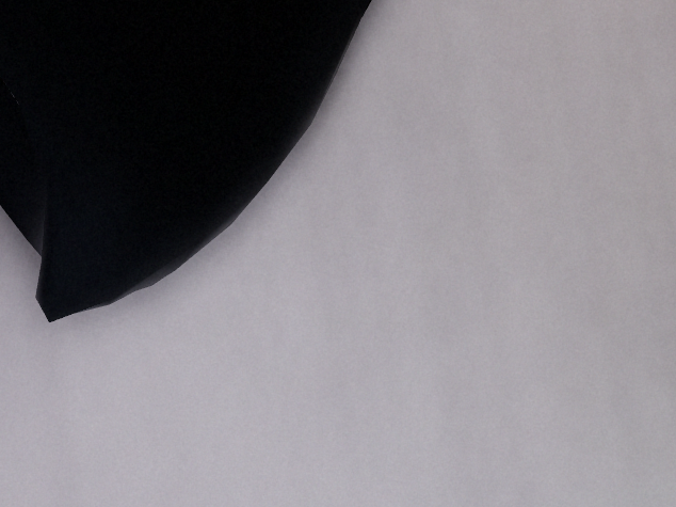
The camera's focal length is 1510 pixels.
[request] Estimate the camera's range to the spot at column 180, row 157. I need it in m.
[reply] Around 0.219 m.
[request] Is the spot at column 144, row 139 or is the spot at column 469, row 416 the farther one from the camera?
[reply] The spot at column 469, row 416.
[request] Estimate the camera's range to the spot at column 19, row 497. I need it in m.
[reply] Around 0.239 m.
